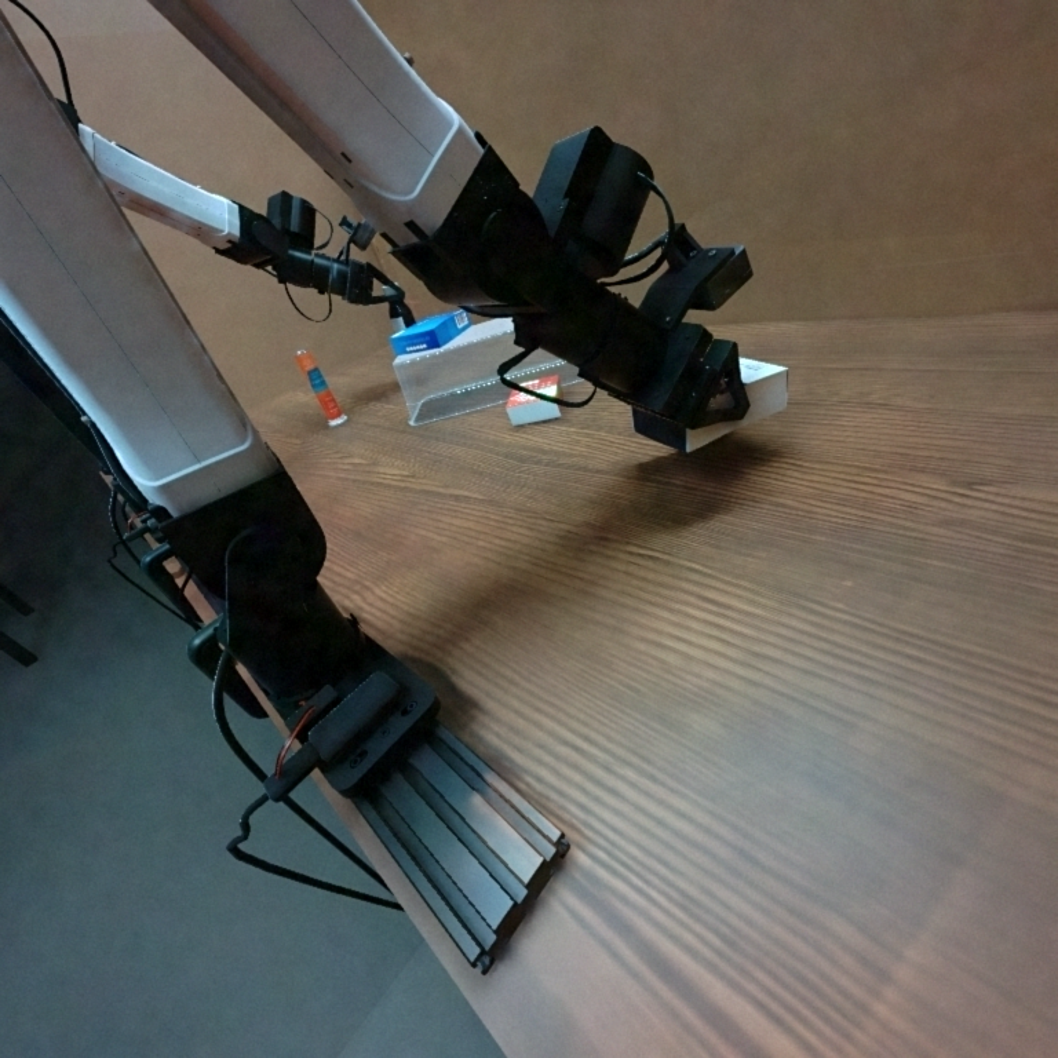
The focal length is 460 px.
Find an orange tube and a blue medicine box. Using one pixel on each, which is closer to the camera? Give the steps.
Orange tube: at (320, 387), depth ~ 82.8 cm
Blue medicine box: at (442, 329), depth ~ 69.1 cm
Compare the depths: 69.1 < 82.8
Answer: blue medicine box
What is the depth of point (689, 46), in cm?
58.7
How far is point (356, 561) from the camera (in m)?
0.476
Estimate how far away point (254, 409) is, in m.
1.155
